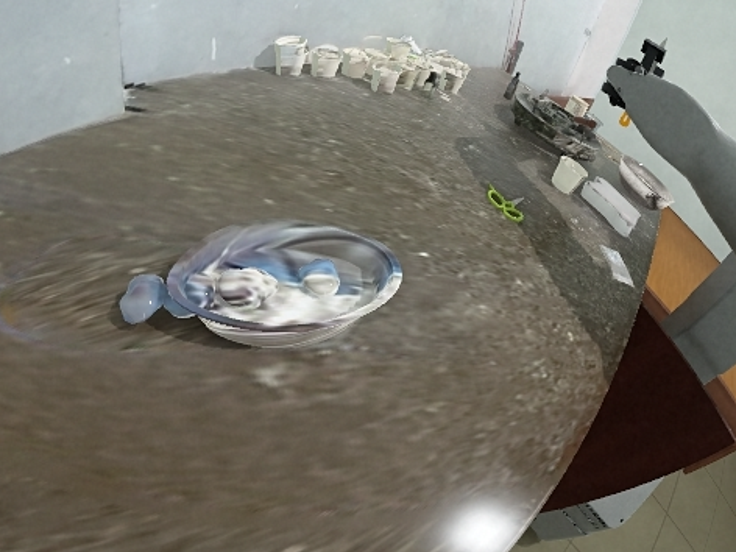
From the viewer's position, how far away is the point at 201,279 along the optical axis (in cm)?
23.3

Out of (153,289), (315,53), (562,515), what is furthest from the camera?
(562,515)

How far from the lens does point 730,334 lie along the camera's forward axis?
473mm

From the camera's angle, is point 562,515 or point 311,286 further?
point 562,515

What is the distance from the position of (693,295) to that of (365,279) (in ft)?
2.858

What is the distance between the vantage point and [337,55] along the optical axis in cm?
58.6

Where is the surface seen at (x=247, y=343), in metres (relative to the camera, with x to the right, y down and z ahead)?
(-0.087, 0.050, 0.249)

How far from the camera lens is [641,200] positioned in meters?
0.675

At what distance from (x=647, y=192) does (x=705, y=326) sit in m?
0.328

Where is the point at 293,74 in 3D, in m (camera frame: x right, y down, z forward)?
(-0.130, -0.364, 0.570)

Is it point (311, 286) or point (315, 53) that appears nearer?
point (311, 286)

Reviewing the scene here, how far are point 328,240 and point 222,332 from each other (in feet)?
0.361

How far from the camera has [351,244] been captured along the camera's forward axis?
28.7 cm

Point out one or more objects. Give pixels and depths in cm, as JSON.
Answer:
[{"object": "large dark round container", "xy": [535, 108], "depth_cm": 67.5}, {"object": "shallow oval container", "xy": [309, 273], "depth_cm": 26.3}, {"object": "white block", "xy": [613, 201], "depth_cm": 56.0}, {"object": "paper cup", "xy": [292, 49], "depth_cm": 52.3}]

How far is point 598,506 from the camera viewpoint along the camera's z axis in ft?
2.303

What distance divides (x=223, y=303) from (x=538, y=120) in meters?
0.706

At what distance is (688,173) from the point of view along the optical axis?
1.002ft

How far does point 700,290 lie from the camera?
60.2cm
